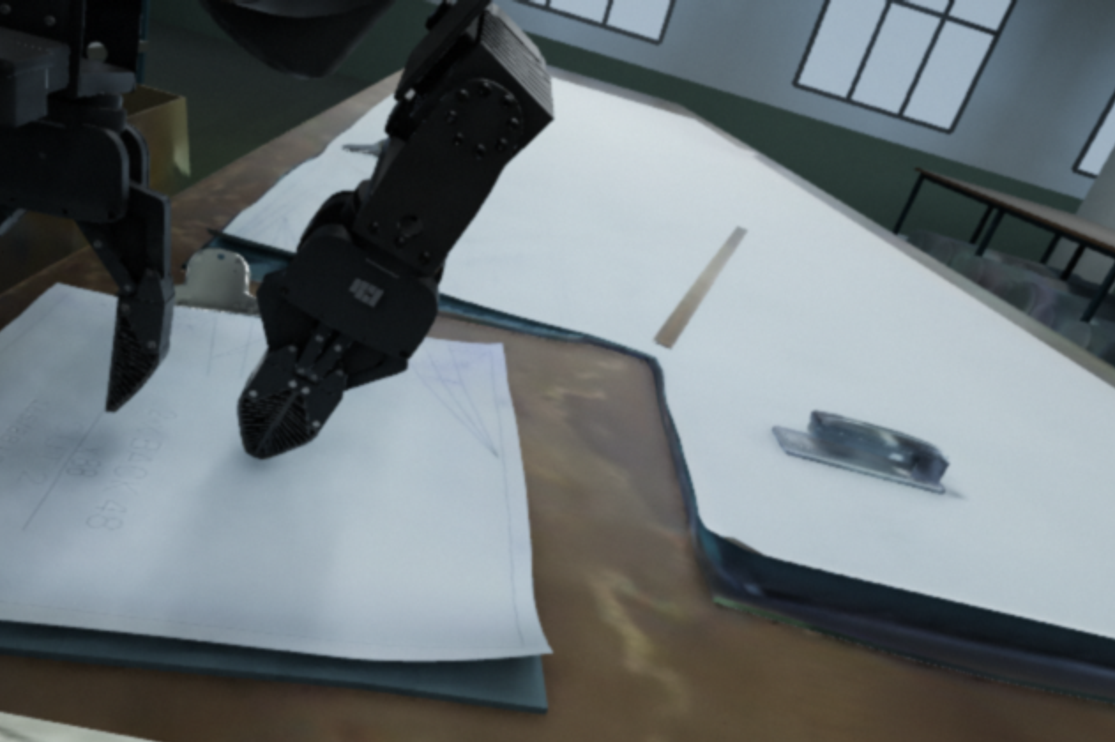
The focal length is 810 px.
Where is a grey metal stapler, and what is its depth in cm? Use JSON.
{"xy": [847, 449], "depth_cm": 75.2}
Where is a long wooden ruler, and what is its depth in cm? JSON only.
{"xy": [672, 331], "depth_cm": 93.9}
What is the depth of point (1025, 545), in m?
0.68
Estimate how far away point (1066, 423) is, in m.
1.05
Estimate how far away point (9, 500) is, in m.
0.41
